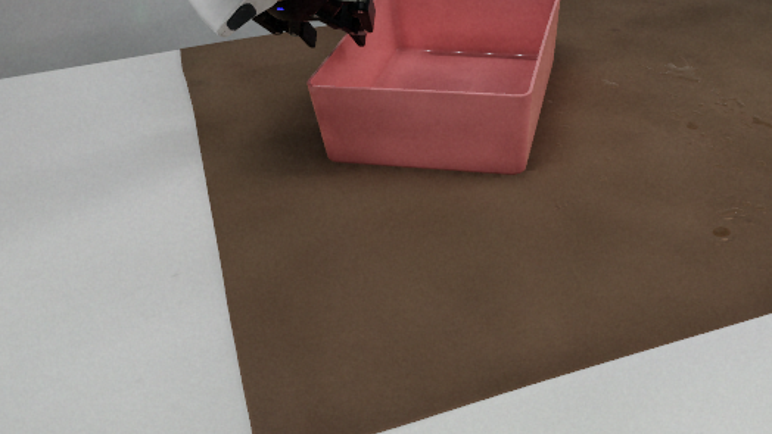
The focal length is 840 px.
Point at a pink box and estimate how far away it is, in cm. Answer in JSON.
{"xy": [485, 108], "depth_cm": 86.1}
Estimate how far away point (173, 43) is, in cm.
179.9
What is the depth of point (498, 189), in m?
0.89
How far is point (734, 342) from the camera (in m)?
0.68
